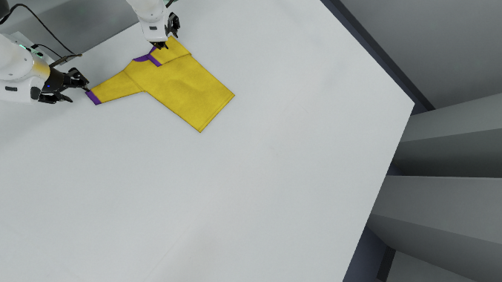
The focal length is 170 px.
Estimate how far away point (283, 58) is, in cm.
102.1
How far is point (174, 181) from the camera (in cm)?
70.7
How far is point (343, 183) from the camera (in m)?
0.980
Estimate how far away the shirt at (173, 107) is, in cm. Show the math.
Physical size ≈ 42.0 cm
Endpoints: (128, 64), (200, 132)
Apparent size = sqrt((200 - 128)^2 + (132 - 64)^2) = 99 px
Distance = focal length * physical size / apparent size = 170 * 42.0 / 99 = 72.1 cm
